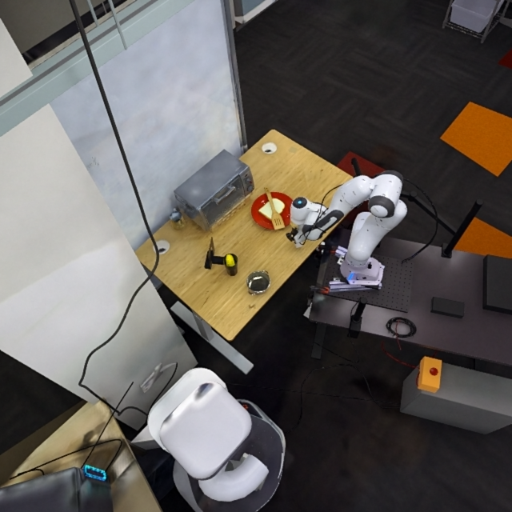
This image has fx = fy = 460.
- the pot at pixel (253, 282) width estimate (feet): 0.4
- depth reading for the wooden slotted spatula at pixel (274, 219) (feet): 8.4
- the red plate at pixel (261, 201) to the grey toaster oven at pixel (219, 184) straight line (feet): 1.0
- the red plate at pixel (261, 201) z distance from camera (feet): 8.7
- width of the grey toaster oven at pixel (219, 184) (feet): 0.9
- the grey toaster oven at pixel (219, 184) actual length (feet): 1.4
